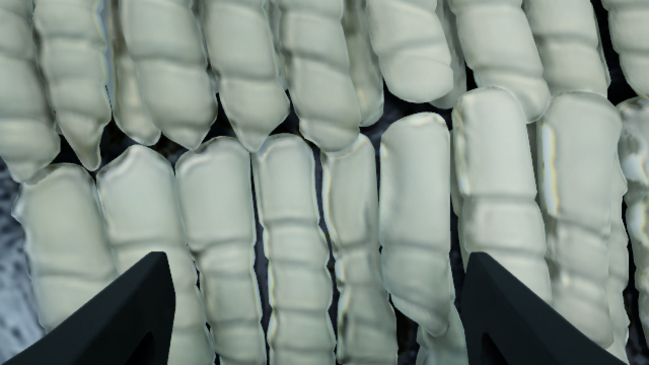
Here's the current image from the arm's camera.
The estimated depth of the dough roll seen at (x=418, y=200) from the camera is 16.5 cm.
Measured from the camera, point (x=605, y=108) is 16.8 cm away.
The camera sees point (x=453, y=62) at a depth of 18.9 cm.
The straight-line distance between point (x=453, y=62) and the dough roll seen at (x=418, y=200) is 5.4 cm.
